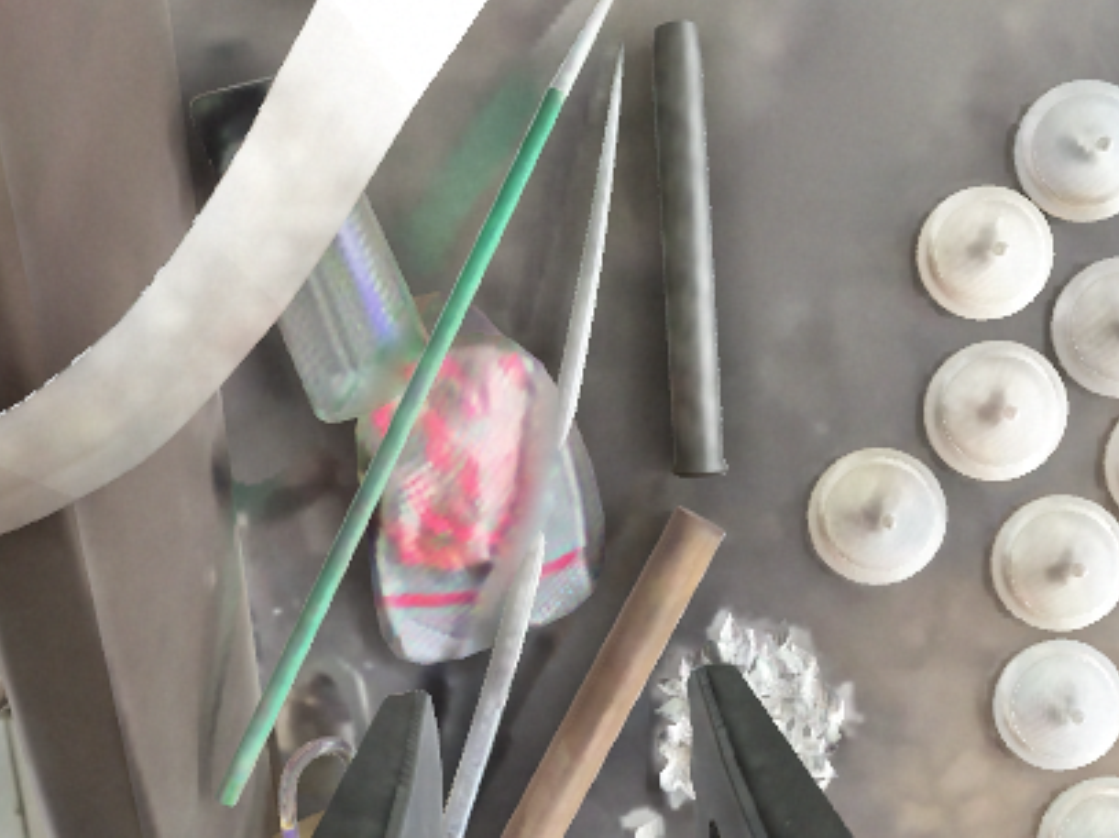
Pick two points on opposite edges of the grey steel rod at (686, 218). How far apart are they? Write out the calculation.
Real size ≈ 8.8 cm
Edges: (677, 22), (700, 477)
Apparent size = √((700 − 677)² + (477 − 22)²) = 456 px
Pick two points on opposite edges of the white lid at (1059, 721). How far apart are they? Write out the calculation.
Real size ≈ 2.7 cm
Edges: (1059, 640), (1059, 769)
Apparent size = 769 − 640 = 129 px
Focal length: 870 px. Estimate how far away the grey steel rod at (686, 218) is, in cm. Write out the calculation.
Depth = focal length × real size ÷ apparent size = 870 × 8.8 ÷ 456 = 16.8 cm
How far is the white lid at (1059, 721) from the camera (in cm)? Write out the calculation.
Depth = focal length × real size ÷ apparent size = 870 × 2.7 ÷ 129 = 18.2 cm
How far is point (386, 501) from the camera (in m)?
0.171
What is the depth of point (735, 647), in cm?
17.8
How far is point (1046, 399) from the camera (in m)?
0.176
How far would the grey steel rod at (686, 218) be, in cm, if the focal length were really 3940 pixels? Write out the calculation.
Depth = focal length × real size ÷ apparent size = 3940 × 8.8 ÷ 456 = 76.0 cm
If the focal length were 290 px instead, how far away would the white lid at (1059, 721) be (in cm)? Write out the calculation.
Depth = focal length × real size ÷ apparent size = 290 × 2.7 ÷ 129 = 6.1 cm
